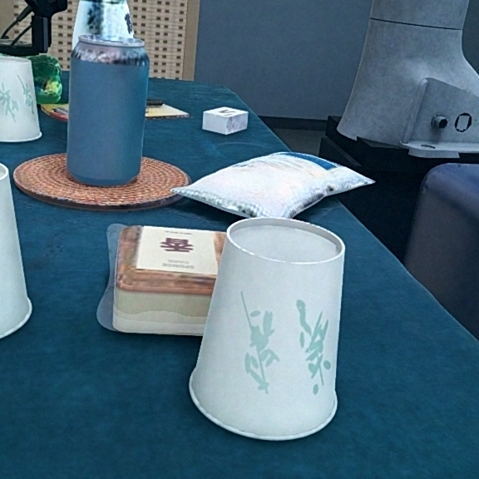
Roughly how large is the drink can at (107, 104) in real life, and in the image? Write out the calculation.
Real span: about 12.9 cm
Edges: (103, 186), (111, 35)
Span in the image = sqrt((111 - 103)^2 + (186 - 35)^2) = 151 px
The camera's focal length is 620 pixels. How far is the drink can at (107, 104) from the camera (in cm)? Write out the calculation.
Depth = focal length * real span / span in the image = 620 * 12.9 / 151 = 53.0 cm
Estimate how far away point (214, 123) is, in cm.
81.2
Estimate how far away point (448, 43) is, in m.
0.716
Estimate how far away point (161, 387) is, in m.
0.299
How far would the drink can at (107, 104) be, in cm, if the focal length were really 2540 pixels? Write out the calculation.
Depth = focal length * real span / span in the image = 2540 * 12.9 / 151 = 217.0 cm
